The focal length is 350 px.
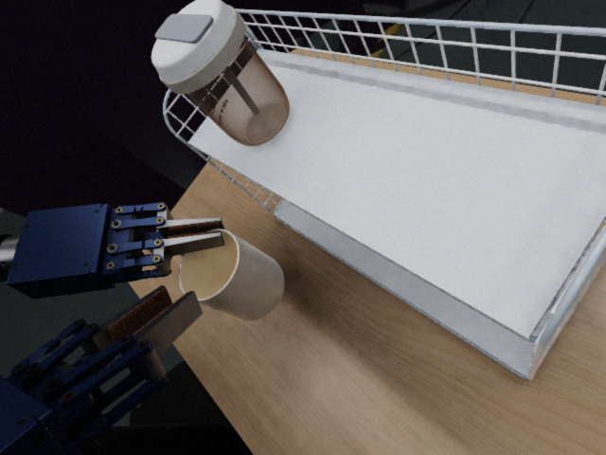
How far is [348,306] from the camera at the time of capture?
45.5 centimetres

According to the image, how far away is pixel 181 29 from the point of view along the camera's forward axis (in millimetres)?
268

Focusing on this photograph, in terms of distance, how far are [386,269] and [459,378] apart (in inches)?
5.49

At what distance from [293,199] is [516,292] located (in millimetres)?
176

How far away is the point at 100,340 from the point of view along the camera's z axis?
0.836 ft

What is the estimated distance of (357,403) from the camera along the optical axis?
0.402 meters

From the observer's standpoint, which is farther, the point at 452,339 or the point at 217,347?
the point at 217,347

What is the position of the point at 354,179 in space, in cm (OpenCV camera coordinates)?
(4.1, -3.8, 27.8)

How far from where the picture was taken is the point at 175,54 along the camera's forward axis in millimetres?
259

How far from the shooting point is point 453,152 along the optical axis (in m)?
0.246

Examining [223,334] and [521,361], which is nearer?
[521,361]

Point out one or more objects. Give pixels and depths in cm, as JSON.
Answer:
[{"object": "translucent brown cup", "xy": [246, 119], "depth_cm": 31.2}]

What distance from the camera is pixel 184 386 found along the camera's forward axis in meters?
0.822

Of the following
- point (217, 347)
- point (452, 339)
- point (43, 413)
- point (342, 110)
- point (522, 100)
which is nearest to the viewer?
point (43, 413)

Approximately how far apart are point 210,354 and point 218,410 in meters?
0.302

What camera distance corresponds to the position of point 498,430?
1.089 ft

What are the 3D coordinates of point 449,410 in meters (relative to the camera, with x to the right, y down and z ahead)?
(0.148, 0.186, 0.357)

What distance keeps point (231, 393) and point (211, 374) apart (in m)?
0.047
